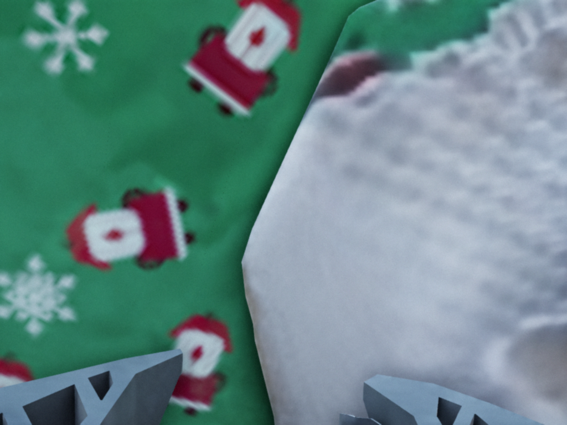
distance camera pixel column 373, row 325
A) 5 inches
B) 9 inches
A
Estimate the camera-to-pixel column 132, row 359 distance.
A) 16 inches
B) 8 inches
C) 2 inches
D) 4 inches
D
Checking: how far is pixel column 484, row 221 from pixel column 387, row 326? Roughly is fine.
1 inch
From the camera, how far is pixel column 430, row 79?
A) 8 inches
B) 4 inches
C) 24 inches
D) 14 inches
B
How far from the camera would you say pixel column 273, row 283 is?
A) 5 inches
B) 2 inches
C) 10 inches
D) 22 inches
A
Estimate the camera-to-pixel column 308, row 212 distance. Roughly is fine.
5 inches
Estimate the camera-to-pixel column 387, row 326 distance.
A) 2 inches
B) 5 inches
B
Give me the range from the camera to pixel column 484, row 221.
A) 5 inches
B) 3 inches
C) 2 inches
A
